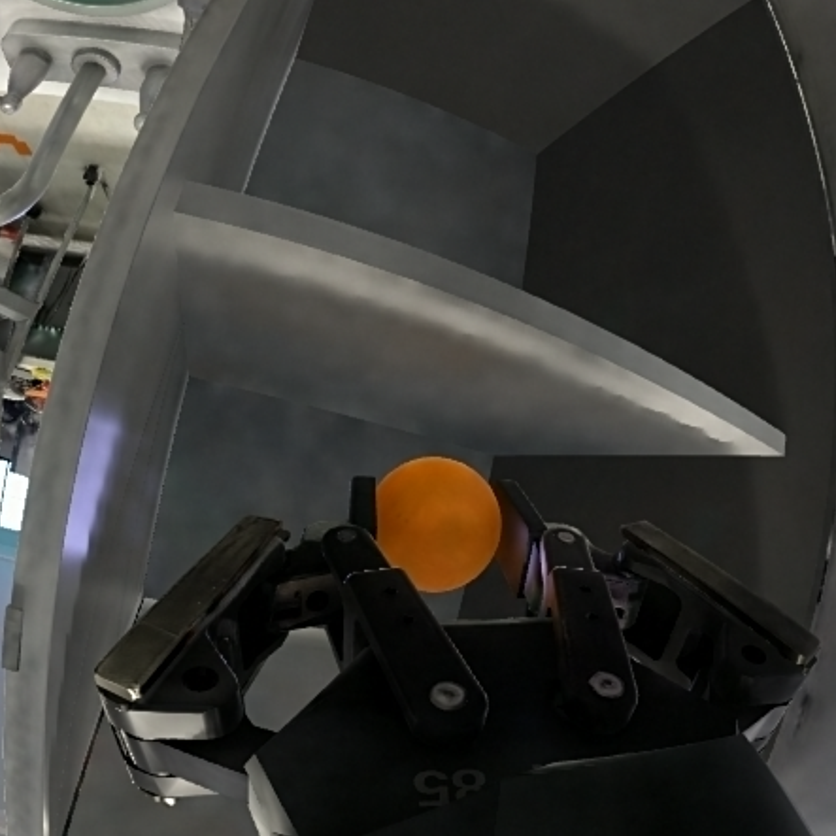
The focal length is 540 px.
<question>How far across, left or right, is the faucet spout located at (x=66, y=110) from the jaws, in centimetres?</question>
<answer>Left by 21.2 centimetres.</answer>
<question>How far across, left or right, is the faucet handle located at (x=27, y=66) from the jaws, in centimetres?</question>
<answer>Left by 24.8 centimetres.</answer>
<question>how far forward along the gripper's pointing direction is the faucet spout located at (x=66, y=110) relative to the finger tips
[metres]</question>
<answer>Approx. 0.171 metres.</answer>
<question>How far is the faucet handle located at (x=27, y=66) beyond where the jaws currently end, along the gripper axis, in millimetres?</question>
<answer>Approx. 174 millimetres.</answer>
